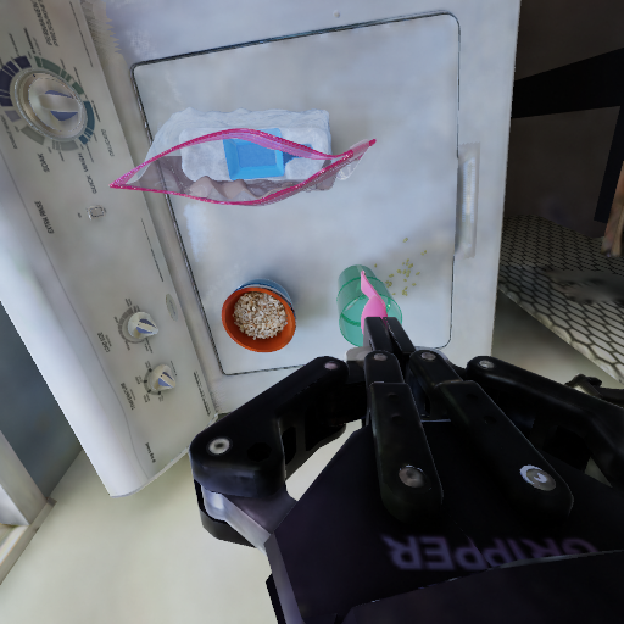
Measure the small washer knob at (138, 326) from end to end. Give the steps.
Actual size ~ 3.5 cm
Endpoints: (129, 331), (152, 320)
Apparent size = sqrt((152 - 129)**2 + (331 - 320)**2) = 25 px
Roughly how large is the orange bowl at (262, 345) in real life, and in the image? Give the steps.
Actual size ~ 11.3 cm
Endpoints: (221, 319), (294, 319)
Apparent size = 294 - 221 = 73 px
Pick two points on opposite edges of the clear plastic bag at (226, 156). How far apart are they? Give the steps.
Actual size ~ 20.4 cm
Endpoints: (146, 155), (361, 158)
Apparent size = sqrt((361 - 146)**2 + (158 - 155)**2) = 215 px
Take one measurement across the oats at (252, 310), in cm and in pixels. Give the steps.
Actual size ~ 8.6 cm
Endpoints: (237, 299), (281, 330)
Apparent size = sqrt((281 - 237)**2 + (330 - 299)**2) = 54 px
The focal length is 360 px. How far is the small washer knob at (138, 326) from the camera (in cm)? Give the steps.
Depth = focal length * actual size / apparent size = 360 * 3.5 / 25 = 50.4 cm
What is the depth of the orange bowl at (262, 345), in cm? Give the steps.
Depth = focal length * actual size / apparent size = 360 * 11.3 / 73 = 55.7 cm
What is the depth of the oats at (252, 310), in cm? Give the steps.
Depth = focal length * actual size / apparent size = 360 * 8.6 / 54 = 57.3 cm
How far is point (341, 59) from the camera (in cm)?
47.6
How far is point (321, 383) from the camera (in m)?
0.113
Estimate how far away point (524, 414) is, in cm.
11.9
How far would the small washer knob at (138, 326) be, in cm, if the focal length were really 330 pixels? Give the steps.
Depth = focal length * actual size / apparent size = 330 * 3.5 / 25 = 46.2 cm
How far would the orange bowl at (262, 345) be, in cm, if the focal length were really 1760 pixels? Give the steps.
Depth = focal length * actual size / apparent size = 1760 * 11.3 / 73 = 272.4 cm
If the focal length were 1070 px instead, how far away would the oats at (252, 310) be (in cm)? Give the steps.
Depth = focal length * actual size / apparent size = 1070 * 8.6 / 54 = 170.4 cm
